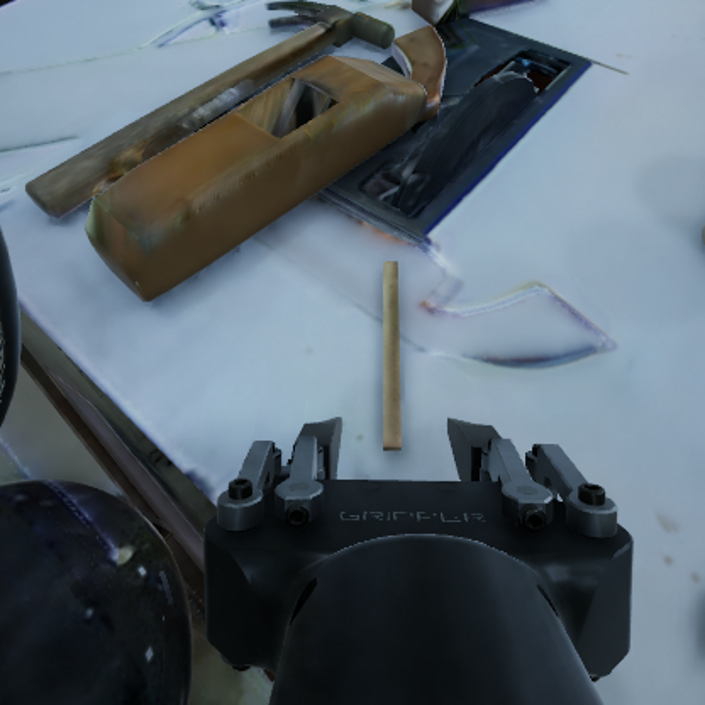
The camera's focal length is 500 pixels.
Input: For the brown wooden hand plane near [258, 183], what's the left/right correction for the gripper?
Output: left by 7.6 cm
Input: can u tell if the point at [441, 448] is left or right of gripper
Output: right
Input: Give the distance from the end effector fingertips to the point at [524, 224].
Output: 16.6 cm
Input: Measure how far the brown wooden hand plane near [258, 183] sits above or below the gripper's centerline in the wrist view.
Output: up by 11.7 cm
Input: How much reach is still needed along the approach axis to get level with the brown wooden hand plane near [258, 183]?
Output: 6.7 cm
